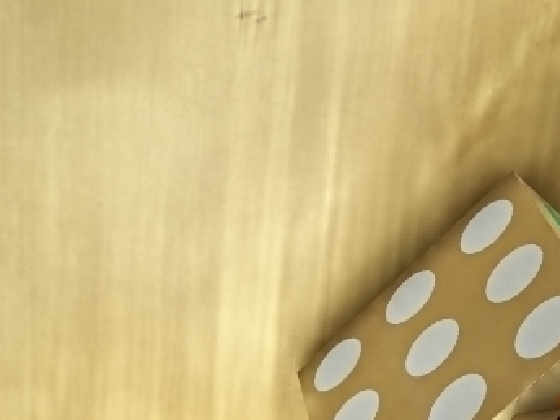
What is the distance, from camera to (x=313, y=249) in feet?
1.07

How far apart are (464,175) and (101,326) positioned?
9.0 cm

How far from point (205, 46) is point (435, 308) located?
75 mm

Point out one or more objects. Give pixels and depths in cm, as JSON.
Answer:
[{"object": "patterned cube", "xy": [552, 334], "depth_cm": 26.9}]

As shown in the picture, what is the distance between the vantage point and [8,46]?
0.974 ft

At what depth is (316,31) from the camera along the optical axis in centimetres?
30.4

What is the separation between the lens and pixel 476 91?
0.31 metres

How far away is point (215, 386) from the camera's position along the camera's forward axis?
1.104 ft

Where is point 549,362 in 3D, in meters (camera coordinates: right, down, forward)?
(0.050, 0.028, 0.264)

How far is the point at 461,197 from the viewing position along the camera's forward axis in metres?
0.32

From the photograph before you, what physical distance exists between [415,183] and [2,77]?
0.09 m

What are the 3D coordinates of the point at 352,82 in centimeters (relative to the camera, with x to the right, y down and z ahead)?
(1.5, -2.7, 31.0)

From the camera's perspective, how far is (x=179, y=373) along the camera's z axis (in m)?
0.33

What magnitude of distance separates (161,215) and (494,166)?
0.07 metres

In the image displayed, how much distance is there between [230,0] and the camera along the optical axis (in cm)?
29.9
